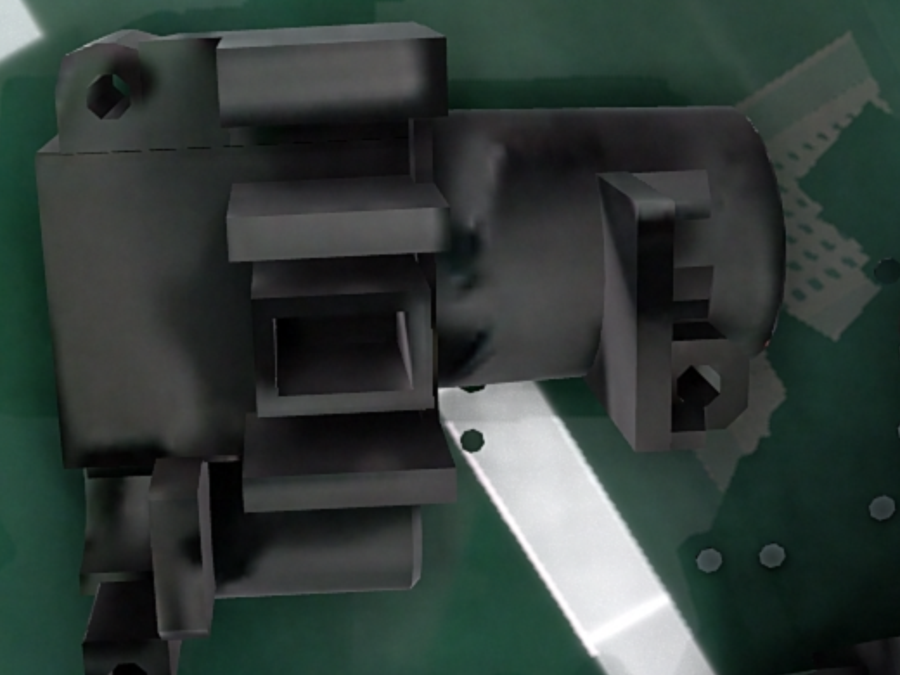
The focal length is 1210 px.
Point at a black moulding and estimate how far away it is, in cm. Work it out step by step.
Pixel: (295, 270)
Edges: (54, 373), (782, 306)
Size in pixels = sqrt((782 - 54)**2 + (373 - 306)**2) = 731 px
True size ~ 6.8 cm
Distance = focal length * true size / size in pixels = 1210 * 6.8 / 731 = 11.3 cm
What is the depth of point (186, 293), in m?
0.111
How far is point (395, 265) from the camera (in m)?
0.106
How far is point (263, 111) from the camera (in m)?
0.094
